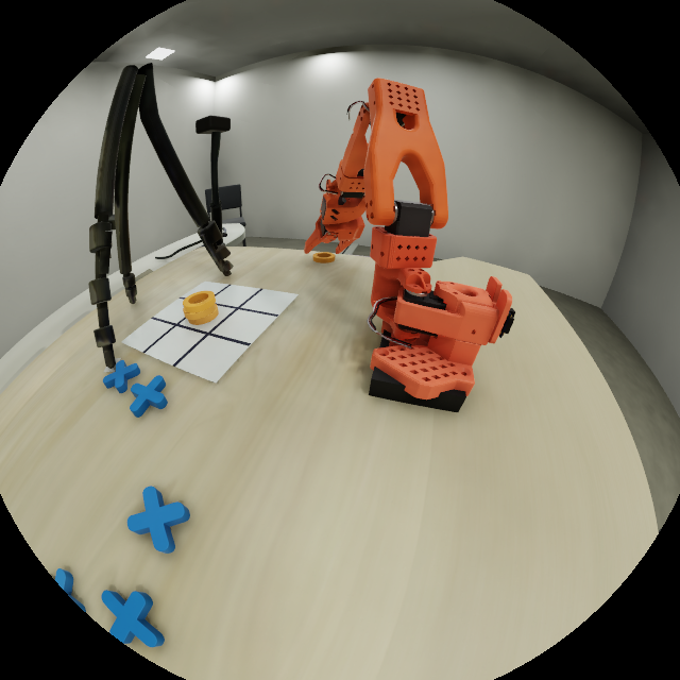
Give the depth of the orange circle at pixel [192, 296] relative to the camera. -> Maybe 0.284 metres.
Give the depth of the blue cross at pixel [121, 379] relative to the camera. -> Maybe 0.189 metres.
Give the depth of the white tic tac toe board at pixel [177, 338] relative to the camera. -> Maybe 0.259 metres.
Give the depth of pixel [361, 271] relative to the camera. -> Maybe 0.430 metres.
